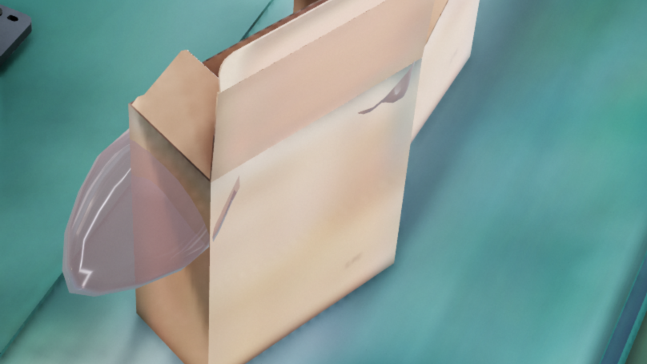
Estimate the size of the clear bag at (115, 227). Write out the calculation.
Real size ≈ 8.6 cm
Opposite edges: (80, 187), (160, 278)
Size in pixels = √((160 − 80)² + (278 − 187)²) = 121 px
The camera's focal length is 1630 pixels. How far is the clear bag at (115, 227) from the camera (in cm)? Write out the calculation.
Depth = focal length × real size ÷ size in pixels = 1630 × 8.6 ÷ 121 = 115.9 cm
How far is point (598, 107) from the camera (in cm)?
145.8
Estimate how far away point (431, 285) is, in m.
1.298
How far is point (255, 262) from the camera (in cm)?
114.6
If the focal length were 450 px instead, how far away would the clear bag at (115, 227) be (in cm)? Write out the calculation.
Depth = focal length × real size ÷ size in pixels = 450 × 8.6 ÷ 121 = 32.0 cm
